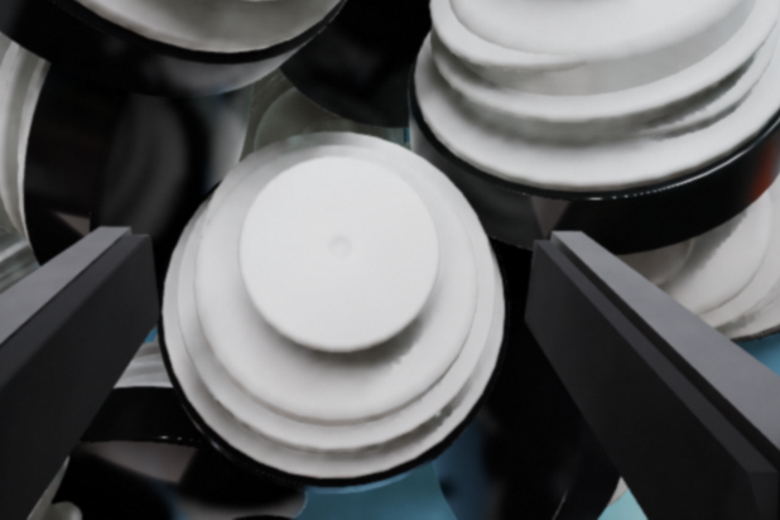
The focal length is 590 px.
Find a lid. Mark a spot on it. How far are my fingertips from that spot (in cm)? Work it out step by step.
Where the fingertips would meet: at (342, 277), depth ~ 8.0 cm
Lid: at (303, 256), depth ~ 8.8 cm
Ahead = object depth - fingertip depth = 8.8 - 8.0 = 0.8 cm
Right of the fingertips ~ -0.6 cm
Down from the fingertips ~ -0.3 cm
Total distance = sqrt(ahead**2 + right**2 + down**2) = sqrt(0.8**2 + (-0.6)**2 + (-0.3)**2) = 1.0 cm
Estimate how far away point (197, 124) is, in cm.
11.9
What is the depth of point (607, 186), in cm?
9.9
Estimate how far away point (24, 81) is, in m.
0.106
